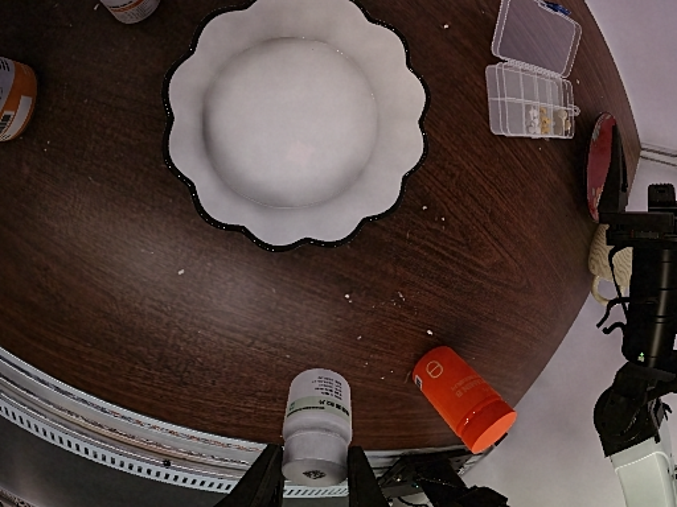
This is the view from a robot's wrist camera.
Question: Tell me the distance between the camera and the white scalloped bowl at <247, 126>.
Answer: 155 millimeters

Question: Between the orange bottle at <458, 390> and the small white pill bottle at <307, 398>, what's closest to the camera?
Answer: the small white pill bottle

Question: Is the clear plastic pill organizer at <554, 41> in excess of 400 millimeters from the lens? Return a boolean.
Answer: false

Question: Camera-wise, the point at <622, 267> or the point at <431, 73>, which is closer?
Answer: the point at <431, 73>

Question: The point at <541, 391> is how far from the camera?
Answer: 466 millimeters

Question: how far away is the point at <446, 193> from the camera in this shot
Answer: 223 millimeters

